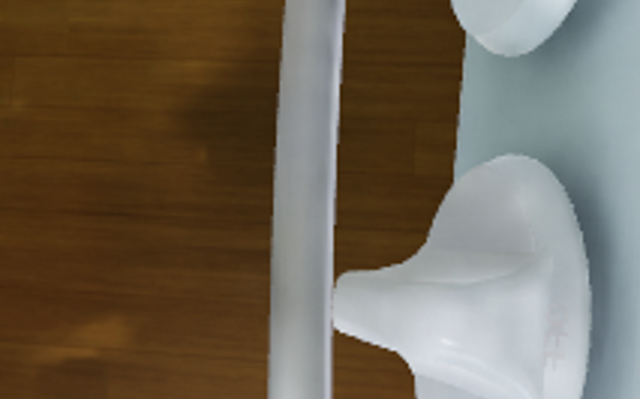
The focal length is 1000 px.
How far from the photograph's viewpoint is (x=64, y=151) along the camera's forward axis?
3.556 ft

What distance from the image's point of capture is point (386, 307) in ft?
0.475

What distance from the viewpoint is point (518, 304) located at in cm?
13.7

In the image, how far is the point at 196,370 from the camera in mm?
1049

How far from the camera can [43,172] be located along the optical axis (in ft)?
3.561

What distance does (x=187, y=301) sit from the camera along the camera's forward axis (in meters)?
1.055

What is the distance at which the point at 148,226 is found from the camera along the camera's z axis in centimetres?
106.6

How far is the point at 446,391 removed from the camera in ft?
0.546
